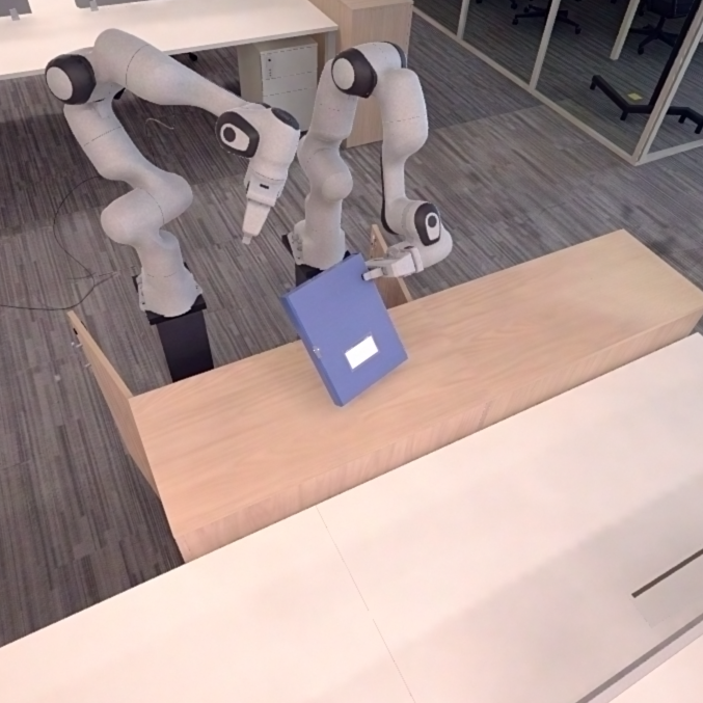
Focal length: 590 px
Distance of the cabinet door at x=120, y=397 from camera < 1 meter?
Answer:
No.
what depth is the blue folder at x=355, y=358 at
Answer:
Around 1.51 meters.
Estimate, in the real 3D scene, the distance from the blue folder at x=355, y=358 to the cabinet door at x=120, y=397.
Answer:
Around 0.70 meters.
Distance of the spot at pixel x=347, y=324 from the lens?
Answer:
Around 1.49 meters.
camera to the spot at pixel x=138, y=669 distance pls
Answer:
Around 1.30 meters.
the spot at pixel x=62, y=604 or the spot at pixel x=322, y=377 nearer to camera
Answer:
The spot at pixel x=322, y=377.
Depth of the spot at pixel x=123, y=288 minus depth of the spot at pixel x=391, y=403?
Answer:
Around 1.50 meters.
Give an estimate of the distance between the spot at pixel x=347, y=324 and the spot at pixel x=138, y=669.
Answer:
Around 0.89 meters.
